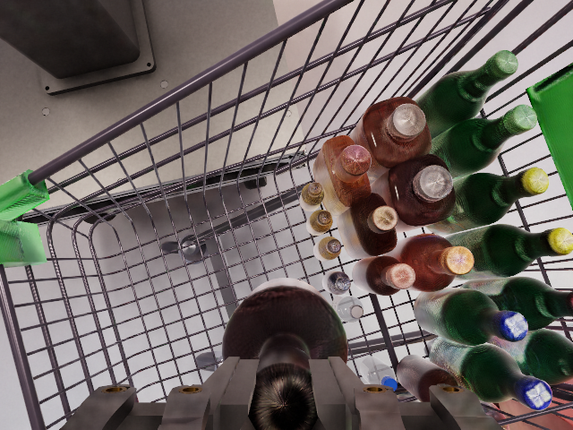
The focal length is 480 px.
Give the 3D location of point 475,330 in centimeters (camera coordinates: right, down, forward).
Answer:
(20.1, 12.2, 50.7)

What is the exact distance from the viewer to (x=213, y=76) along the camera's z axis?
37.2cm

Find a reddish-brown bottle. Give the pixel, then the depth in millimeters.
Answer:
[387,271], 512 millimeters

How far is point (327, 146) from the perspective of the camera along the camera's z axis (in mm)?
560

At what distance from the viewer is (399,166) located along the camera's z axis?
21.90 inches

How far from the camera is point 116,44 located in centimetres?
65.9

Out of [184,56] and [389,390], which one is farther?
[184,56]

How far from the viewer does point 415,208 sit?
0.548 meters

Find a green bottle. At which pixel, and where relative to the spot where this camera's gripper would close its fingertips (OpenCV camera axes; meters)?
(465, 316), offset (0.195, 0.045, 0.339)

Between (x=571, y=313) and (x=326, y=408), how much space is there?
0.457 metres

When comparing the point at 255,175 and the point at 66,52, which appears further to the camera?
the point at 255,175

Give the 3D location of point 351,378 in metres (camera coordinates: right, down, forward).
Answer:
(0.021, 0.052, 0.151)

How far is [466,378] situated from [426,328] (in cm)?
10.1

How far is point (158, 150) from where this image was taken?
0.719m

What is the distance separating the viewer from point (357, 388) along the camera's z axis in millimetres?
122

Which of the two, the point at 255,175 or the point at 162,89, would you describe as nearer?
the point at 162,89

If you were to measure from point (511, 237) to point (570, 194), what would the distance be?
74 mm

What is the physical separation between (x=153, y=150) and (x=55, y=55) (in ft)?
0.594

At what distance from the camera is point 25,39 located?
60.1 centimetres

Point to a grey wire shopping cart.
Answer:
[21,247]
